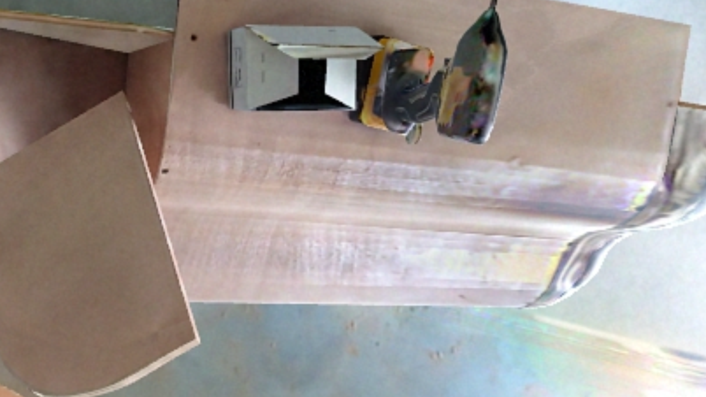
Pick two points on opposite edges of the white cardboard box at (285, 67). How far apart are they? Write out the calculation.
Physical span ≈ 14.8 cm
Edges: (228, 67), (356, 67)
Span in the image = 356 - 228 = 128 px
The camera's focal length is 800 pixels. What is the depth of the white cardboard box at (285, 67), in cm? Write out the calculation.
Distance = focal length * physical span / span in the image = 800 * 14.8 / 128 = 92.5 cm
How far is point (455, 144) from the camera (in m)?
1.057
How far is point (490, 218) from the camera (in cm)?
118.6
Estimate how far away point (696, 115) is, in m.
1.191
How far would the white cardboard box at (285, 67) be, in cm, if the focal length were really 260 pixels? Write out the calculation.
Distance = focal length * physical span / span in the image = 260 * 14.8 / 128 = 30.1 cm
